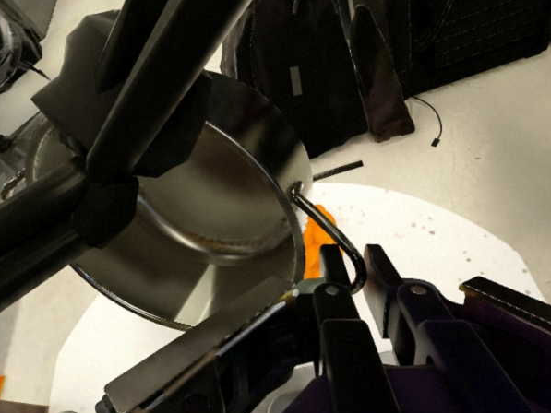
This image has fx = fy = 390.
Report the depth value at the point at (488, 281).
Around 12.0cm

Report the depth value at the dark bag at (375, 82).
Around 91.8cm

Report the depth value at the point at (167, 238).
Around 24.7cm

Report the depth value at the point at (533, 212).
Around 84.2cm

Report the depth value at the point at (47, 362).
Around 101.9cm

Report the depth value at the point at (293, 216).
Around 14.4cm

